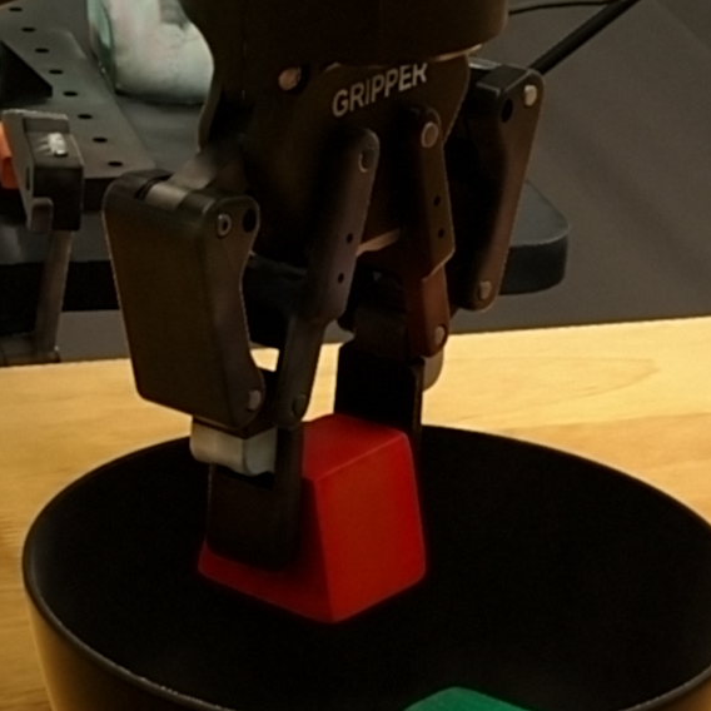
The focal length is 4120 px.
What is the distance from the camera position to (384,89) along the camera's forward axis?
3.055ft

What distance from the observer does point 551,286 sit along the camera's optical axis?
1471 millimetres

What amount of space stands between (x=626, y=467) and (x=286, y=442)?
10.67 inches

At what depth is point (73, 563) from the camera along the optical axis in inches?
39.10

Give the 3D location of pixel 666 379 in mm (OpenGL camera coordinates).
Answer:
(95, -7, -1254)

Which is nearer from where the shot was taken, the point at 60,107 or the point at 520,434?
the point at 520,434

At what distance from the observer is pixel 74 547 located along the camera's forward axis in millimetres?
994

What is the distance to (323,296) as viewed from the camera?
0.92 m

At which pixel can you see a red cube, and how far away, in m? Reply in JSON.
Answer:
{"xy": [339, 528], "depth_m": 0.955}

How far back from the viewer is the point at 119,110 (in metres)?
1.51

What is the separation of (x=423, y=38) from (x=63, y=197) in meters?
0.49

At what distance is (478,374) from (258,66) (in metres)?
0.36

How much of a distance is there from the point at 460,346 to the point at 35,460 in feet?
0.53

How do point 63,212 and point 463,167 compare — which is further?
point 63,212

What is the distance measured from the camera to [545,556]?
103.5cm

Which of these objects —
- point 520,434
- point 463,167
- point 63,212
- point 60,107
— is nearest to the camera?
point 463,167

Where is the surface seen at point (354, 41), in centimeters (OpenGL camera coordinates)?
(0.0, 6.8, -89.2)

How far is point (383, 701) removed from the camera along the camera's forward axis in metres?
1.03
